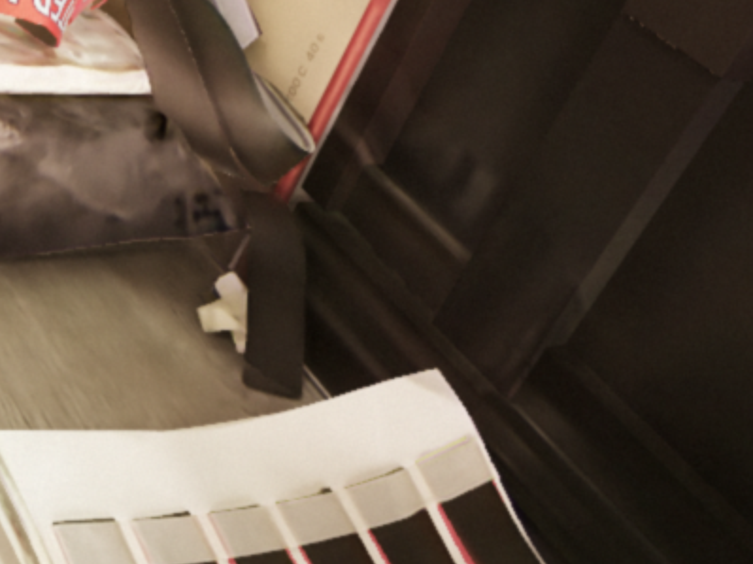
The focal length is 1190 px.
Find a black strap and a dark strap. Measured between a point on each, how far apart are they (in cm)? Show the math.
Black strap: at (204, 55), depth ≈ 53.6 cm
Dark strap: at (280, 272), depth ≈ 57.8 cm
Difference across the image ≈ 10.5 cm
Depth difference = 57.8 - 53.6 = 4.2 cm
Total distance = √(difference across the image² + depth difference²) = √(10.5² + 4.2²) = 11.3 cm
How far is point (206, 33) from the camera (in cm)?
53.0
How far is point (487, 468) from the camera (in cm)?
48.6
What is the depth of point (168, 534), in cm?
40.3
